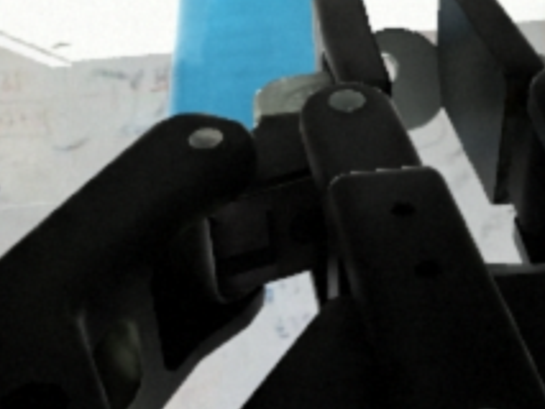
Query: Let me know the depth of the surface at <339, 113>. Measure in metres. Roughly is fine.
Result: 0.12 m
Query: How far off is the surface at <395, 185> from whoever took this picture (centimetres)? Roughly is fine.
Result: 9 cm
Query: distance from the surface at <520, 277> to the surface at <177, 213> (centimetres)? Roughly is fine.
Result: 4 cm
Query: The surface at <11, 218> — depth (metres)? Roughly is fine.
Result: 1.44 m
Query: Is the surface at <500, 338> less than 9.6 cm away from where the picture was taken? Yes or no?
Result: yes
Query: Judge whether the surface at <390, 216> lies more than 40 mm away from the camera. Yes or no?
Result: yes
